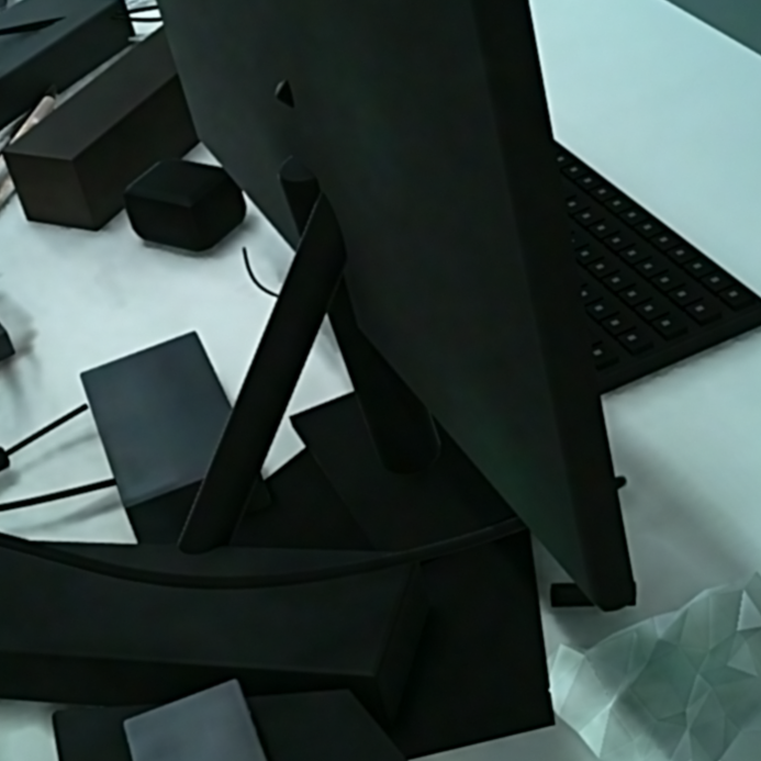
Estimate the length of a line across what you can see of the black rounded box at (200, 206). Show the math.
Real size ≈ 9.1 cm
Opposite edges: (123, 193), (245, 215)
Size in the image = √((245 − 123)² + (215 − 193)²) = 124 px
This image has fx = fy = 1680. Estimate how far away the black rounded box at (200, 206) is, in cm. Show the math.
Distance = focal length × real size / size in the image = 1680 × 9.1 / 124 = 123.3 cm
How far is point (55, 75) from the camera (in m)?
1.50
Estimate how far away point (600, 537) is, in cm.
65.1
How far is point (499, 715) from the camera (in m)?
0.78
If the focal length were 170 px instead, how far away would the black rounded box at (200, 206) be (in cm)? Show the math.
Distance = focal length × real size / size in the image = 170 × 9.1 / 124 = 12.5 cm
